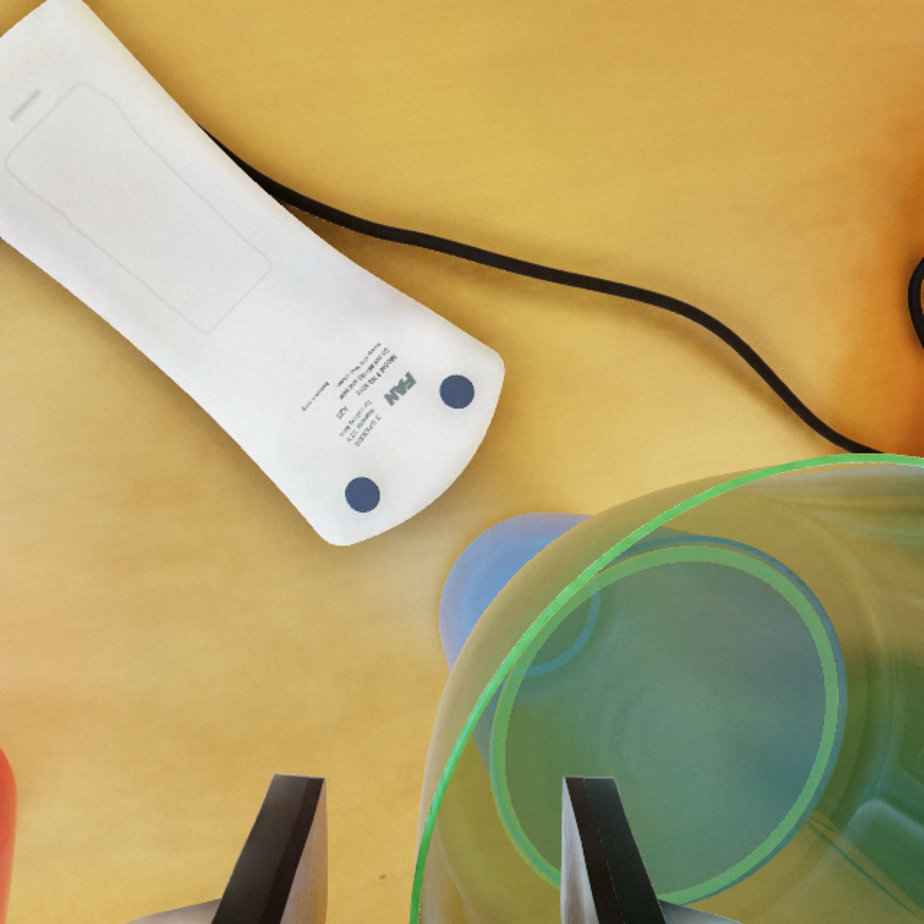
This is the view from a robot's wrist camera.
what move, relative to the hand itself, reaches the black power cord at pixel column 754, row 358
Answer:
3.3 inches right; 2.4 inches up; 5.4 inches forward
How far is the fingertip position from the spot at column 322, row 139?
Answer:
6.6 inches
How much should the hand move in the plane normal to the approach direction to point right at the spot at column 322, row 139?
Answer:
1.3 inches left; 4.5 inches up
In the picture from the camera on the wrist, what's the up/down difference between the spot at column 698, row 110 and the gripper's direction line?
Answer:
5.0 inches up
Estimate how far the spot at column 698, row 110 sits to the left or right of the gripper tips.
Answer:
2.6 inches right
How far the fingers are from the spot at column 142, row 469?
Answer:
5.3 inches
